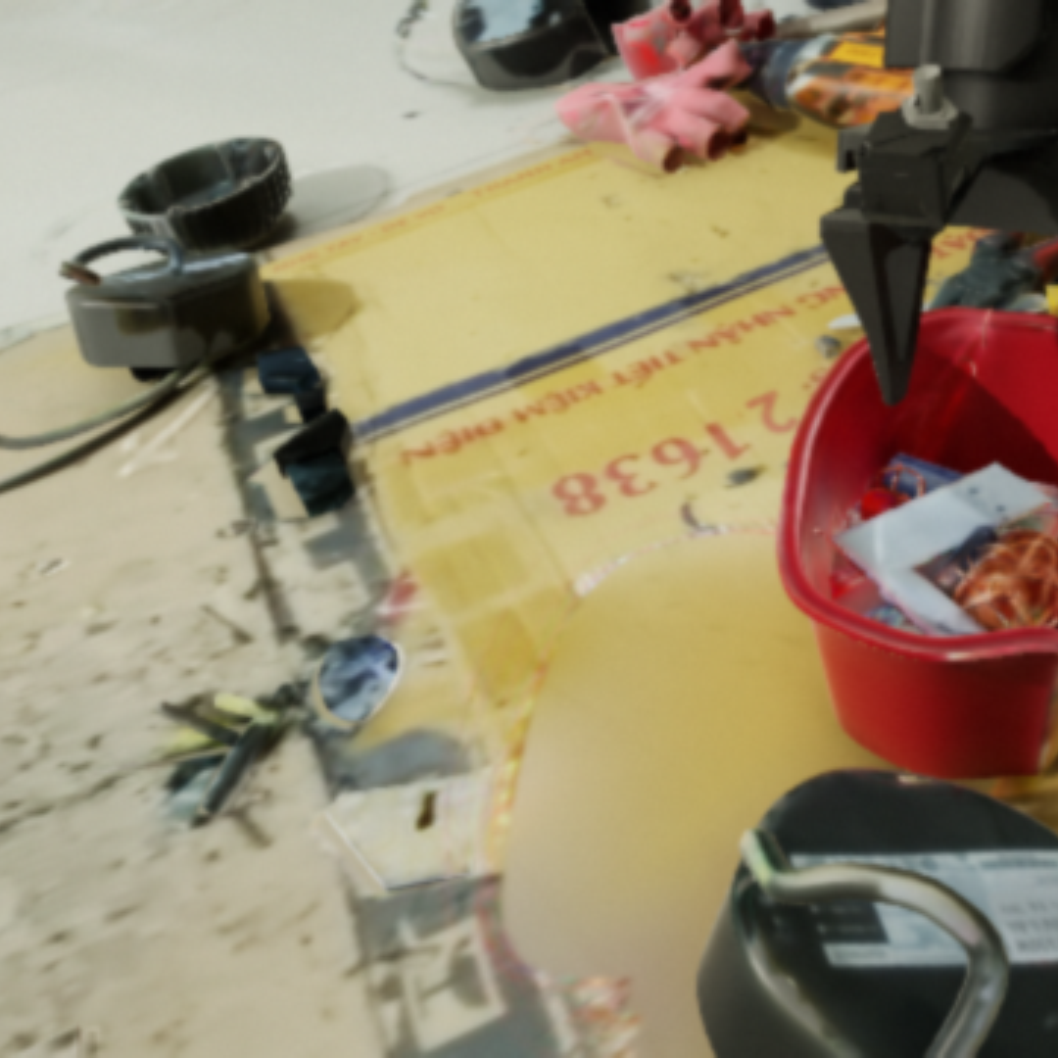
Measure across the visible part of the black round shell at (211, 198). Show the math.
True size ≈ 12.2 cm
Edges: (126, 220), (290, 179)
Size in the image = √((290 − 126)² + (220 − 179)²) = 169 px
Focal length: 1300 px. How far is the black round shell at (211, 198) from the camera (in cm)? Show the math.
Distance = focal length × true size / size in the image = 1300 × 12.2 / 169 = 93.8 cm
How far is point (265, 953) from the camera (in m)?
0.481
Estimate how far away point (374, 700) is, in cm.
55.9
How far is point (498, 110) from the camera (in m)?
1.075
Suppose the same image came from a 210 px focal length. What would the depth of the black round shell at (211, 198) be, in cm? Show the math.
Distance = focal length × true size / size in the image = 210 × 12.2 / 169 = 15.2 cm
